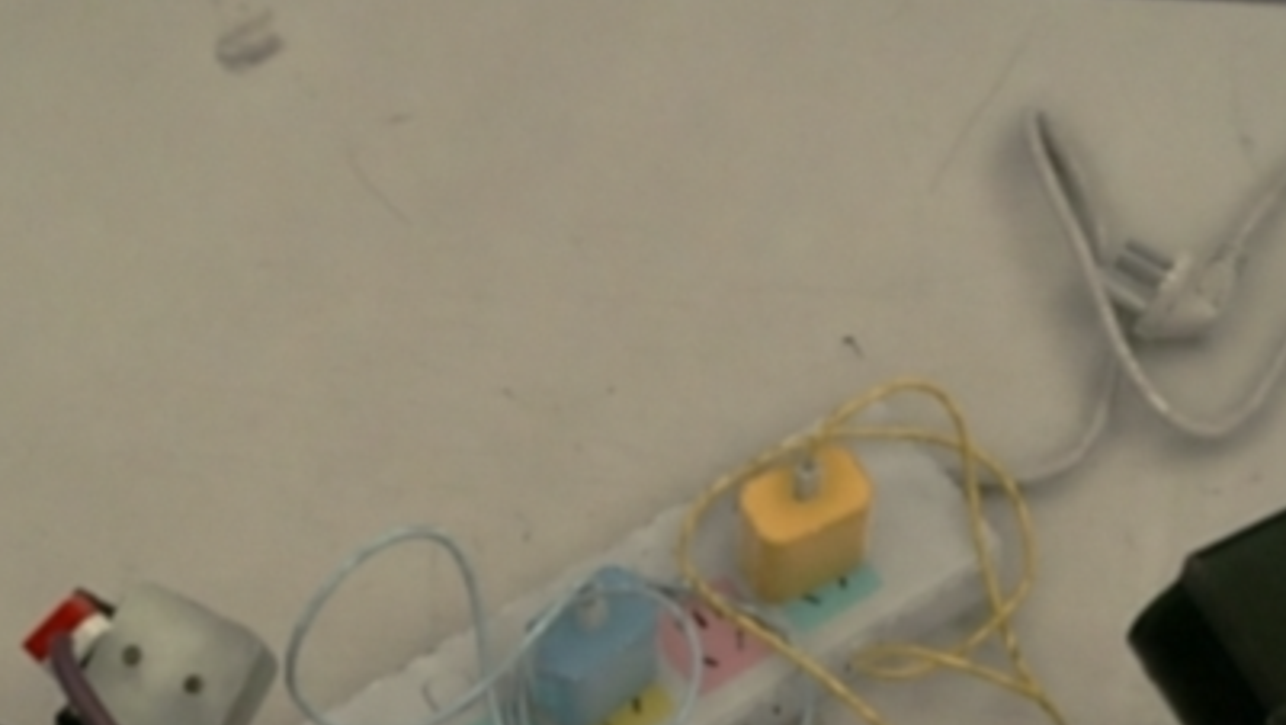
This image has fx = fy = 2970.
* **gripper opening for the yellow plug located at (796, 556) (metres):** 0.05
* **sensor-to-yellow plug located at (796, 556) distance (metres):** 0.97
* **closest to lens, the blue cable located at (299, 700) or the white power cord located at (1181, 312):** blue cable
